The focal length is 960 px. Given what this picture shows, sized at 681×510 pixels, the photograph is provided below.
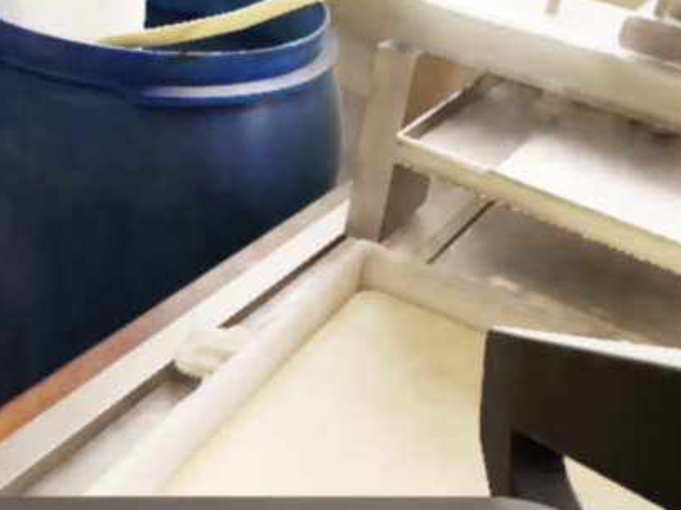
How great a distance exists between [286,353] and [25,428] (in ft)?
0.661

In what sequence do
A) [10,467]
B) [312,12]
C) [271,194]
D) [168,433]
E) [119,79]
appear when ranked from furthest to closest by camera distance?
1. [312,12]
2. [271,194]
3. [119,79]
4. [10,467]
5. [168,433]

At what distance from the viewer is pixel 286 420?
26.61 inches

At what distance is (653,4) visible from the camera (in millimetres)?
877

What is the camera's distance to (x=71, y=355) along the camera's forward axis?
116.2 cm

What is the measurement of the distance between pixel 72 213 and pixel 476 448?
1.882 feet

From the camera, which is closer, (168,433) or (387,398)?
(168,433)

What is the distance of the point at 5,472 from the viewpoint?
2.171 ft

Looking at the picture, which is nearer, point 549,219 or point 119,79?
point 549,219

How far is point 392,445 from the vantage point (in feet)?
2.210

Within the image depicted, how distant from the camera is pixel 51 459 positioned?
2.266 feet

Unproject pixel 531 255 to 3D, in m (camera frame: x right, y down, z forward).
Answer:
(0.213, 0.000, 1.094)

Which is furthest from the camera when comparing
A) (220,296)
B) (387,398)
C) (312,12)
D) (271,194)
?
(312,12)

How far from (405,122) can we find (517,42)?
0.136 m

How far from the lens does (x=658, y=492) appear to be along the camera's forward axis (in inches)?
2.60

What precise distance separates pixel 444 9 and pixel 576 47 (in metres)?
0.127

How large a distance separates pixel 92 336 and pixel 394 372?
0.528 meters

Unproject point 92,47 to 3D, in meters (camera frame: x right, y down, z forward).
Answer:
(-0.264, -0.221, 1.012)

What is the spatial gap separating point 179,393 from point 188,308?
0.130 metres

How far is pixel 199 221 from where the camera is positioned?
1.098 metres

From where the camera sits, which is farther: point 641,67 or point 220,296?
point 220,296

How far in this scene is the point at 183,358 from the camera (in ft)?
2.611

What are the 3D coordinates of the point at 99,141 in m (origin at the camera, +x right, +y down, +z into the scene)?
(-0.263, -0.124, 1.038)
